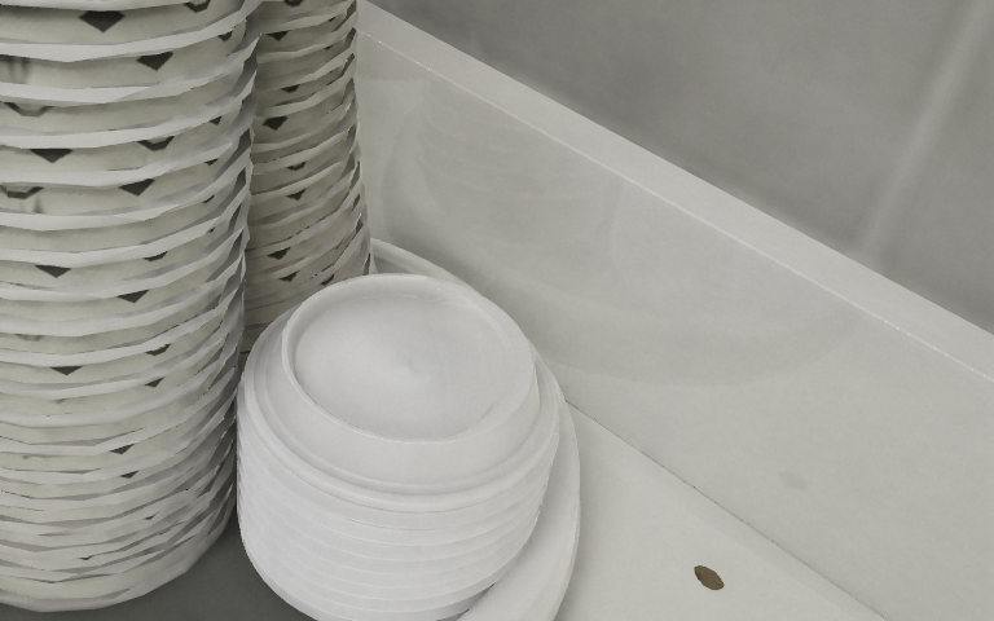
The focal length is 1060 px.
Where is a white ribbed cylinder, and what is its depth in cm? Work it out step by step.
Position in the image: (416, 351)
Opposite edges: (237, 401), (558, 401)
Apparent size = 558 - 237 = 321 px
Actual size: about 9.0 cm
Depth = focal length * actual size / apparent size = 1060 * 9.0 / 321 = 29.7 cm
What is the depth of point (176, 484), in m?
0.287
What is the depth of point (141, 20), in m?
0.204
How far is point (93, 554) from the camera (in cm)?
27.8
